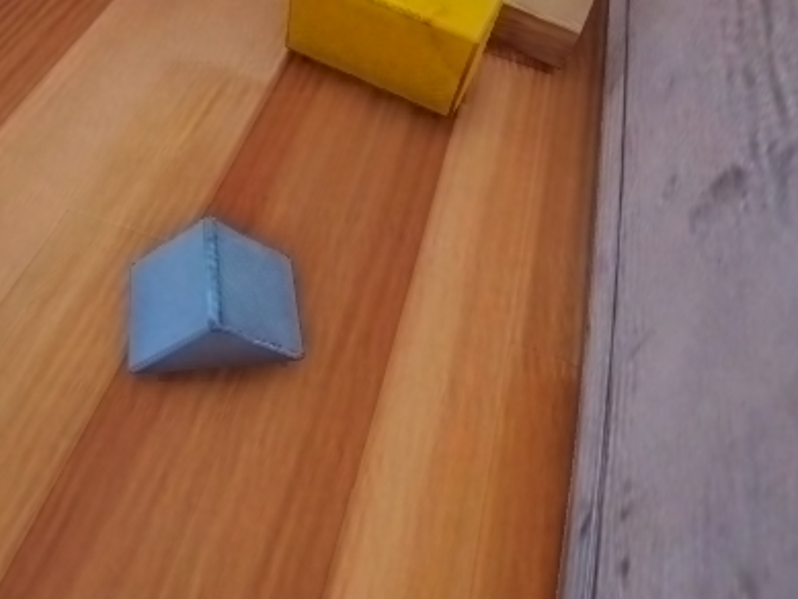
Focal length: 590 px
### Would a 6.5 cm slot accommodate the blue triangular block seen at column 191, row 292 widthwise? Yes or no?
Yes

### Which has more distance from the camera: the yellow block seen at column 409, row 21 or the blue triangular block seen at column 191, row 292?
The yellow block

